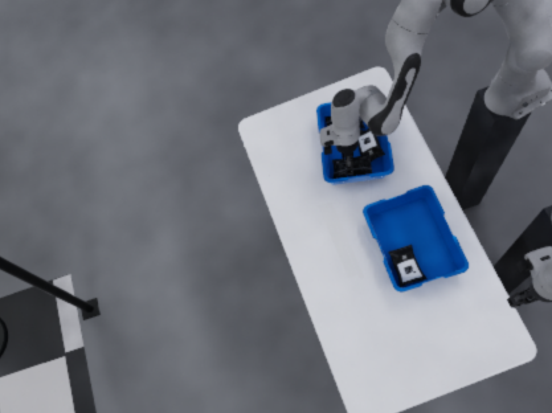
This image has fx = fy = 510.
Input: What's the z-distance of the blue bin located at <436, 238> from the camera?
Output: 174 cm
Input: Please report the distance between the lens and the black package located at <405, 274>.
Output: 170 cm
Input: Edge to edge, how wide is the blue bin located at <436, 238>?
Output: 23 cm
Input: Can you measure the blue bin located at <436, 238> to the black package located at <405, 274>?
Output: 17 cm
